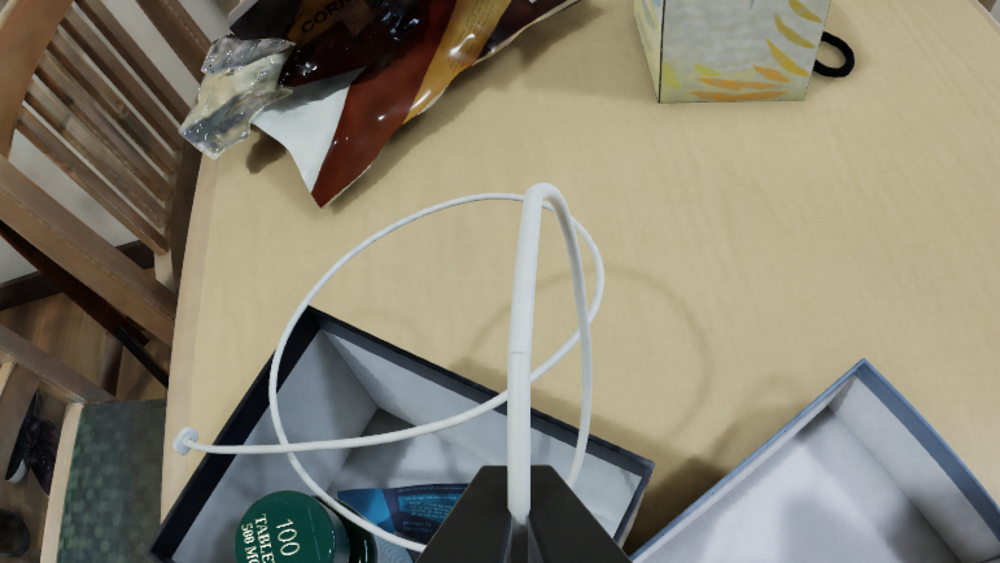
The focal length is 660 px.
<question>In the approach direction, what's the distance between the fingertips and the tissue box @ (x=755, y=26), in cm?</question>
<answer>34.7</answer>
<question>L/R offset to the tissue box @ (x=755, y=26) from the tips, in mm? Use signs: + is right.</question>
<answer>+168</answer>
